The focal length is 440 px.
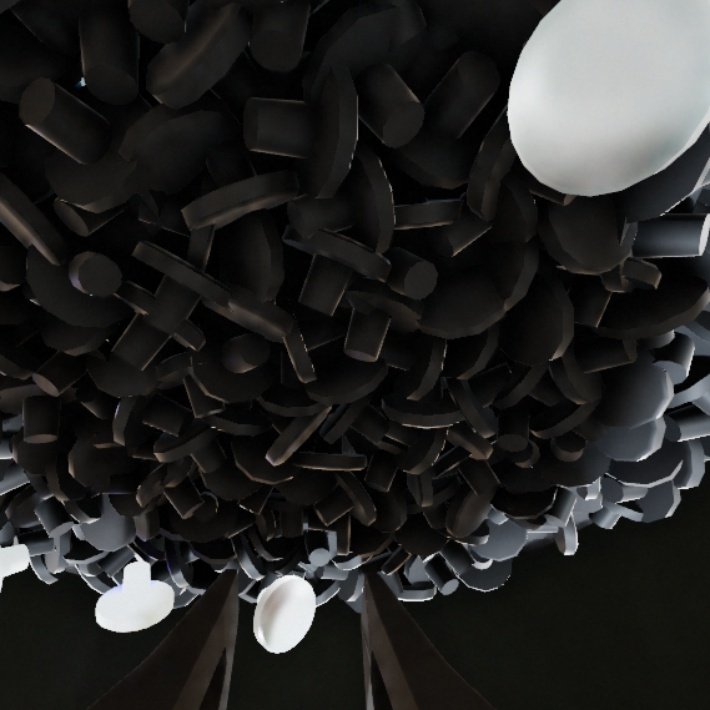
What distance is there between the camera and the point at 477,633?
0.116m

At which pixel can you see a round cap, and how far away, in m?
[283,624], 0.096 m

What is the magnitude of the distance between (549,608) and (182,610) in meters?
0.099

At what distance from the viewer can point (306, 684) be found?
116mm

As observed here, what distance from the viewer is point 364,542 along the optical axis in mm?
99

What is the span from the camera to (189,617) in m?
0.074

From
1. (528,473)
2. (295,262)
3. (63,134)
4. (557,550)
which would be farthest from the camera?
(557,550)

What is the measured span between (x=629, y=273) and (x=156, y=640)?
0.139m

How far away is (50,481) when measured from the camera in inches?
3.10

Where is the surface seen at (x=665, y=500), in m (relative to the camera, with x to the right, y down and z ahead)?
(0.062, 0.029, 0.094)

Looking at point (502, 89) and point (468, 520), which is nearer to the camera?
point (502, 89)

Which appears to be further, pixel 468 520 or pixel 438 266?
pixel 468 520

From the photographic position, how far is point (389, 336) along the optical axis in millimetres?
73

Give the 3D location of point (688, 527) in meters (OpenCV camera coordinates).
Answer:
(0.071, 0.037, 0.101)

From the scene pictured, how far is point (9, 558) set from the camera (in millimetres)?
83

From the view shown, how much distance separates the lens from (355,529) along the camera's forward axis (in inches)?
4.01

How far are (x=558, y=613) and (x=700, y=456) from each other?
0.051 m

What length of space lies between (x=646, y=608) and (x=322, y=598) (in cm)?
7.3
